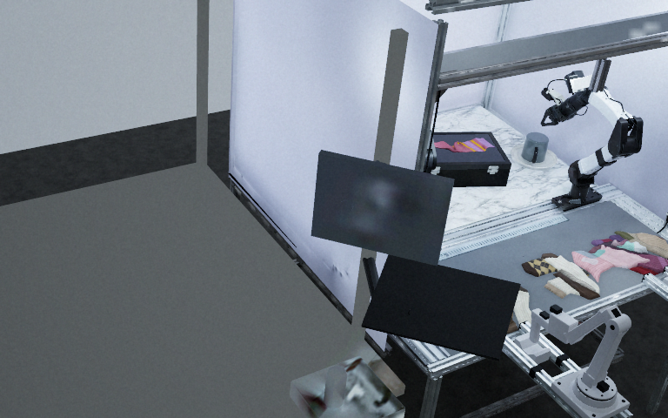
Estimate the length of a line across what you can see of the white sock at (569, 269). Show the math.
Physical size ≈ 21.5 cm
Endpoints: (542, 254), (598, 286)
Size in pixels = √((598 - 542)² + (286 - 254)²) = 64 px
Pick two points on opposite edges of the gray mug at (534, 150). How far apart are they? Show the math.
Physical size ≈ 12.6 cm
Endpoints: (531, 162), (539, 132)
Size in pixels = √((539 - 531)² + (162 - 132)²) = 31 px
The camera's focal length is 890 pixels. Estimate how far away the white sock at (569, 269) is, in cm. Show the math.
Depth = focal length × physical size / size in pixels = 890 × 21.5 / 64 = 299.0 cm
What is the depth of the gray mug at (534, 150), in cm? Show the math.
Depth = focal length × physical size / size in pixels = 890 × 12.6 / 31 = 361.7 cm
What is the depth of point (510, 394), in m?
3.515
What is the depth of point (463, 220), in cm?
312.8
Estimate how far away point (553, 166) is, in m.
3.502
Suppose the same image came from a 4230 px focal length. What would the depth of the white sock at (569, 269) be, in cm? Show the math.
Depth = focal length × physical size / size in pixels = 4230 × 21.5 / 64 = 1421.0 cm
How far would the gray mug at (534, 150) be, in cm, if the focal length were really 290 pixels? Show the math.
Depth = focal length × physical size / size in pixels = 290 × 12.6 / 31 = 117.9 cm
